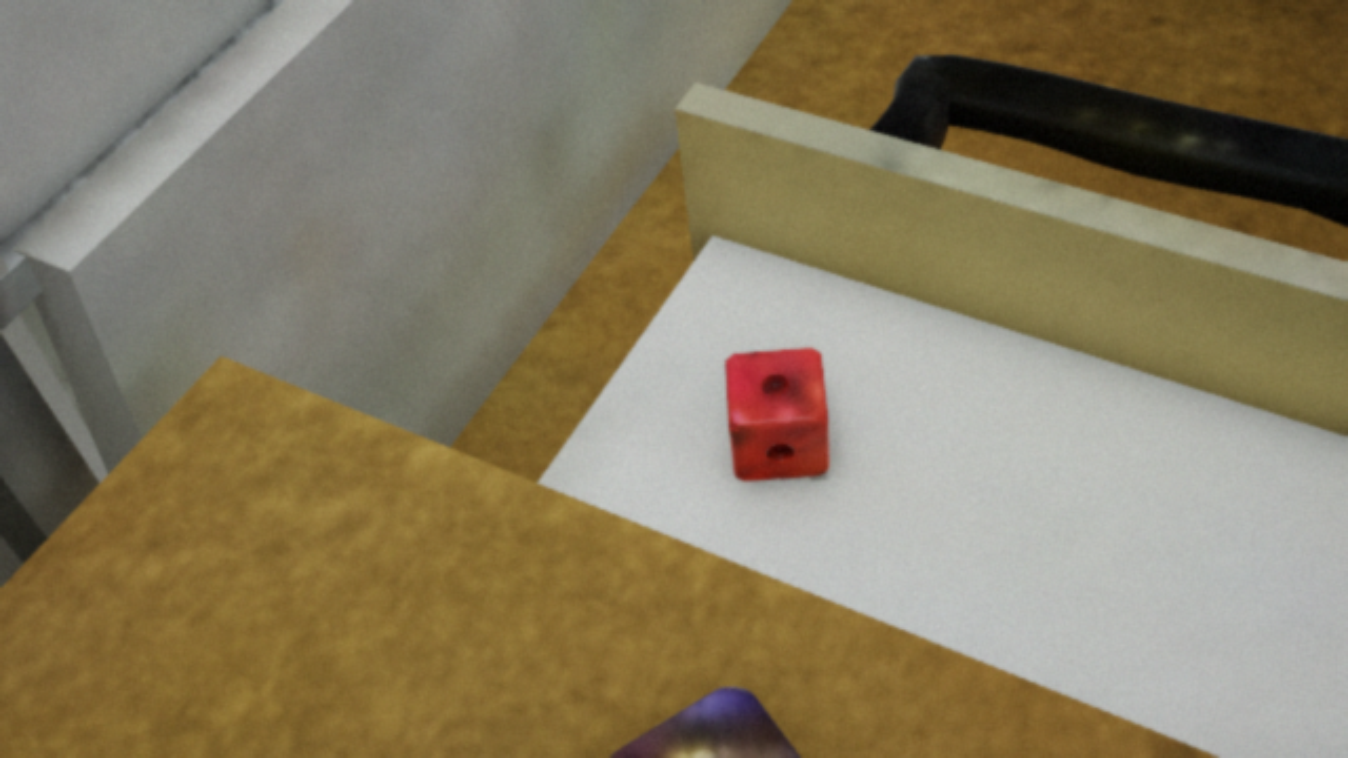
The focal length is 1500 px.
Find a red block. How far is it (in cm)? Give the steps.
Position in the image: (763, 403)
Edge pixels: (772, 351), (782, 477)
Apparent size = √((782 - 772)² + (477 - 351)²) = 126 px
True size ≈ 4.4 cm
Depth = focal length × true size / apparent size = 1500 × 4.4 / 126 = 52.4 cm
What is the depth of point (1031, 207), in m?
0.508
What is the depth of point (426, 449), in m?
0.394
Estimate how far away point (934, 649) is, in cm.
34.6
